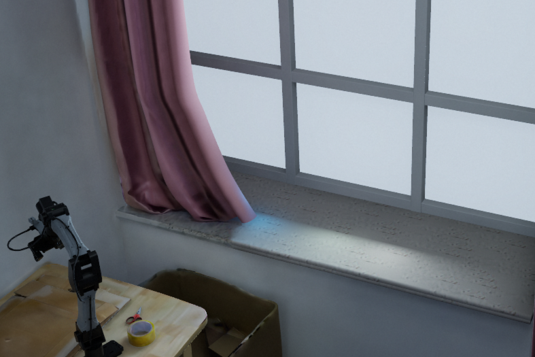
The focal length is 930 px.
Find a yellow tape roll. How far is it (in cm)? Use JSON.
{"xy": [141, 338], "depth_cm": 329.8}
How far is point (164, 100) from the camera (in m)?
3.59
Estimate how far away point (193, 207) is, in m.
3.99
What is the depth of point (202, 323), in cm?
343.3
